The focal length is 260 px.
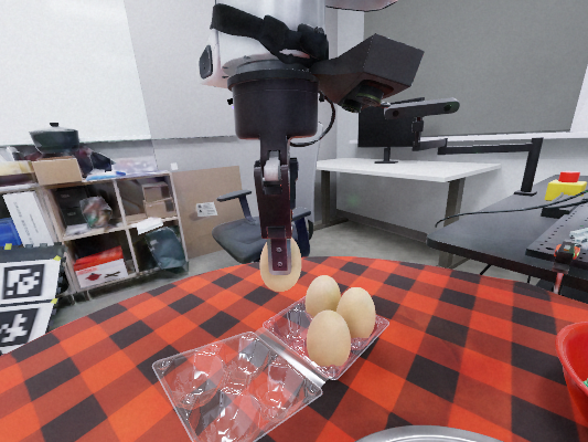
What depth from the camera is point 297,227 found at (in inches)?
43.93

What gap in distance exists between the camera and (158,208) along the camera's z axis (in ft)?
5.982

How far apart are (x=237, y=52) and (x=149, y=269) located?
6.721 ft

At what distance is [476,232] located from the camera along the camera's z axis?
0.579 metres

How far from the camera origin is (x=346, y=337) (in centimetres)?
24.8

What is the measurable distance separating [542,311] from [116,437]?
0.503 m

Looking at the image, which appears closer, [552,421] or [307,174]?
[552,421]

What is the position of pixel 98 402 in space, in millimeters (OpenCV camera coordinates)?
(-191, 177, 244)

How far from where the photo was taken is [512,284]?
411 mm

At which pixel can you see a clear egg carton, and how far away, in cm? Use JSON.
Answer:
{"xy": [225, 391], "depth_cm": 20.4}

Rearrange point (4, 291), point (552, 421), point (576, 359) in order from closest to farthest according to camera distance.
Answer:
point (552, 421) < point (576, 359) < point (4, 291)

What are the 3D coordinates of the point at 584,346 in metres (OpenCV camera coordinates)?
(0.267, 0.116, 0.246)

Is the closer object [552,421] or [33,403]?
[552,421]

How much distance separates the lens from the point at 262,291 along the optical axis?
0.418 metres

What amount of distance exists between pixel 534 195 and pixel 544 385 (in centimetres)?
86.5

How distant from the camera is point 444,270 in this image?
0.461 m

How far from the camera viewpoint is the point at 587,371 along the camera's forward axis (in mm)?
243

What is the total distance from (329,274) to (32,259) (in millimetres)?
1766
